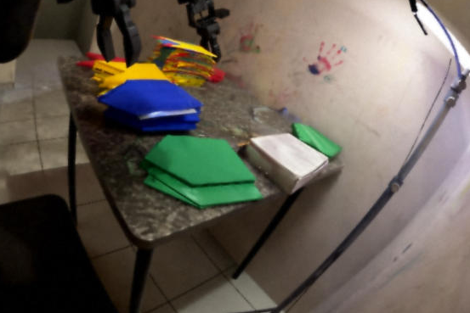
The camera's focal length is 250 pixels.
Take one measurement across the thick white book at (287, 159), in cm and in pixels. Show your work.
Real span ≈ 15.1 cm
Endpoints: (259, 136), (311, 178)
Span in pixels = sqrt((311 - 259)^2 + (178 - 136)^2) = 67 px
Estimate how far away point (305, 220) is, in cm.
94.0
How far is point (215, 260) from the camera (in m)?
1.179
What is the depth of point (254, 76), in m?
0.991
